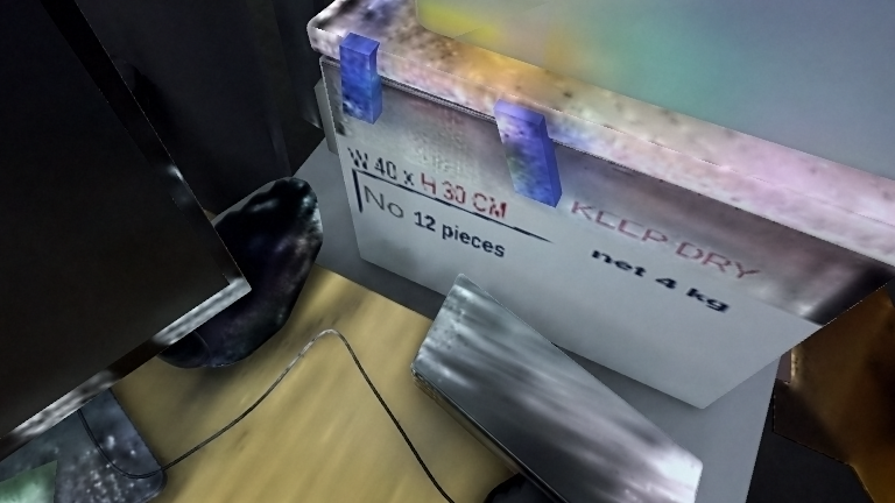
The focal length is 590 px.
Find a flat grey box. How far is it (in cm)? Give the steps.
Pixel: (620, 454)
Edge pixels: (511, 471), (588, 372)
Size in pixels = √((588 - 511)² + (471 - 372)²) = 125 px
Real size ≈ 9.5 cm
Depth = focal length × real size / size in pixels = 590 × 9.5 / 125 = 44.8 cm
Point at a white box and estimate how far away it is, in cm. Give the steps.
Pixel: (591, 209)
Edge pixels: (332, 120), (843, 312)
Size in pixels = √((843 - 332)² + (312 - 120)²) = 546 px
Real size ≈ 39.6 cm
Depth = focal length × real size / size in pixels = 590 × 39.6 / 546 = 42.8 cm
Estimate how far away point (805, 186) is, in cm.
32.9
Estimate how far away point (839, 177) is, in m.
0.332
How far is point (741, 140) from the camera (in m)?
0.346
